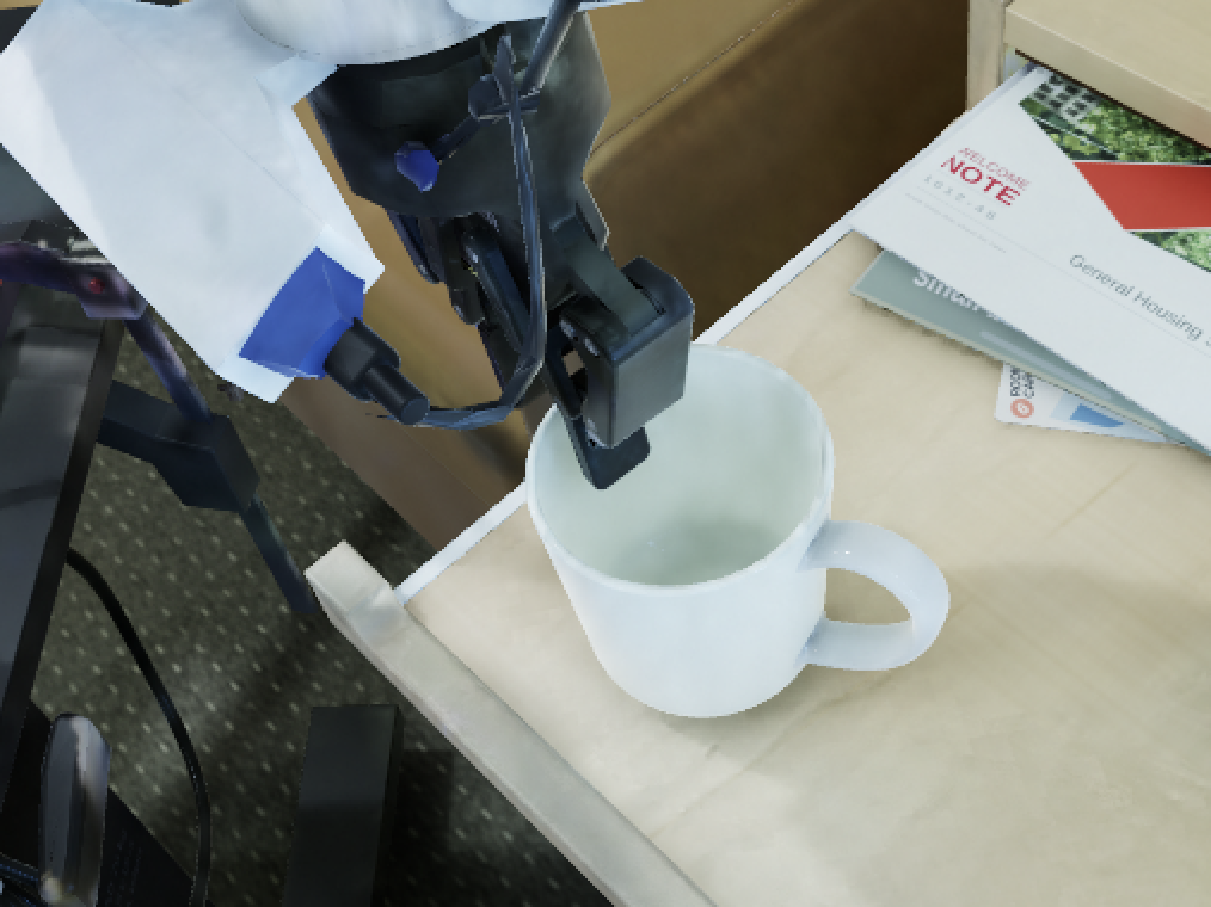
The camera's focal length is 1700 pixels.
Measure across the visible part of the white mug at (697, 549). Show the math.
Physical span ~ 8.8 cm
Edges: (573, 608), (833, 485)
Span in pixels = sqrt((833 - 573)**2 + (608 - 485)**2) = 288 px
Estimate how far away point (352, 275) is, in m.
0.348
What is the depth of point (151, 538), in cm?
154.6
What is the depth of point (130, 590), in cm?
151.5
